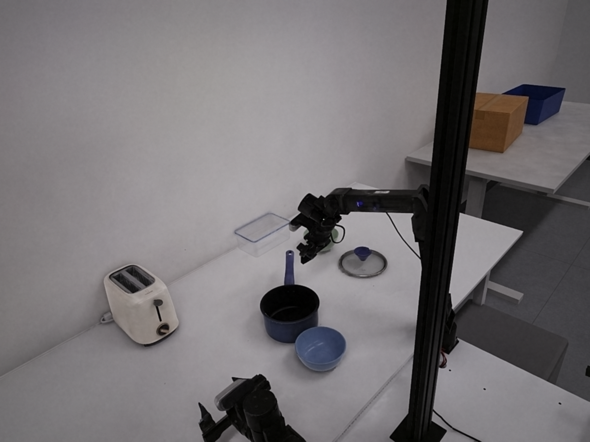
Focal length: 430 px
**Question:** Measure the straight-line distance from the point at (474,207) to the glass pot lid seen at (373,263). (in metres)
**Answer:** roughly 1.12 m

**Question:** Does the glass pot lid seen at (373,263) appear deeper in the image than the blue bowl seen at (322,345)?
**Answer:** yep

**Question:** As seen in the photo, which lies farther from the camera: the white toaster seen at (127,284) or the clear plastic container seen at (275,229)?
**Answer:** the clear plastic container

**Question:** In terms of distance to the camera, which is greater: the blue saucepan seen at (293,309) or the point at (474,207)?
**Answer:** the point at (474,207)

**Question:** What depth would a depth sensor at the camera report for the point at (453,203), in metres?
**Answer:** roughly 0.68 m

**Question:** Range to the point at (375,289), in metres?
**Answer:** roughly 1.40 m

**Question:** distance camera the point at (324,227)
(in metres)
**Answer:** roughly 1.22 m

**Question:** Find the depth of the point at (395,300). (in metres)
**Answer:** roughly 1.35 m

